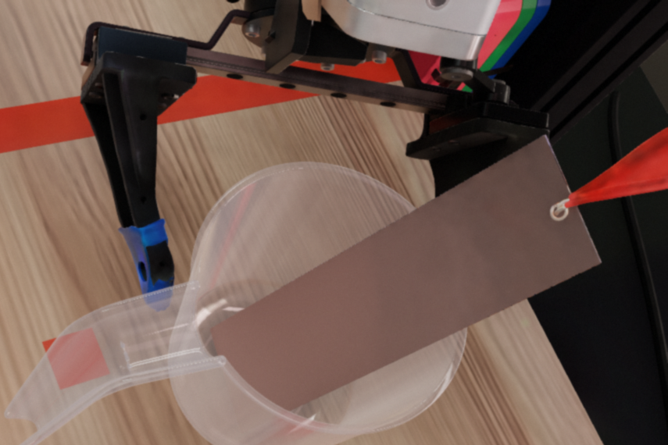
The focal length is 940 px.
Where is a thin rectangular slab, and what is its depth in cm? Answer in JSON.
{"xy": [412, 307], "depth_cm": 31.4}
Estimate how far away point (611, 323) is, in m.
0.745
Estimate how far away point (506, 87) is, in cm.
34.6
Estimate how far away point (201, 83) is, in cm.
42.5
